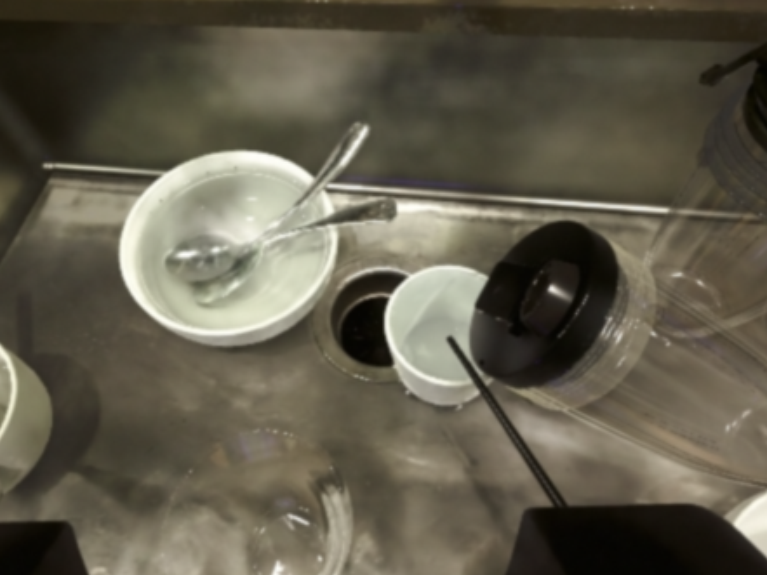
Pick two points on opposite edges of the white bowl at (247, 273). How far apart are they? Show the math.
Real span ≈ 16.3 cm
Opposite edges: (120, 248), (337, 248)
Span in pixels = 337 - 120 = 217 px
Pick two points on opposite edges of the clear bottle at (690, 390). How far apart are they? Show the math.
Real span ≈ 8.1 cm
Opposite edges: (650, 453), (732, 327)
Span in pixels = √((732 - 650)² + (453 - 327)²) = 150 px
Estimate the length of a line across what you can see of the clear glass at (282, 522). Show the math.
Real span ≈ 8.8 cm
Opposite edges: (163, 525), (353, 521)
Span in pixels = √((353 - 163)² + (525 - 521)²) = 190 px
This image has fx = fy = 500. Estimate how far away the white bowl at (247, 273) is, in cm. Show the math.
Depth = focal length · real span / span in pixels = 500 · 16.3 / 217 = 37.6 cm
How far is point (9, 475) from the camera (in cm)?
31.5
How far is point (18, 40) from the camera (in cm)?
39.5
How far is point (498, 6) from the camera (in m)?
0.301
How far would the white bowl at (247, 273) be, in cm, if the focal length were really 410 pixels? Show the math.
Depth = focal length · real span / span in pixels = 410 · 16.3 / 217 = 30.8 cm
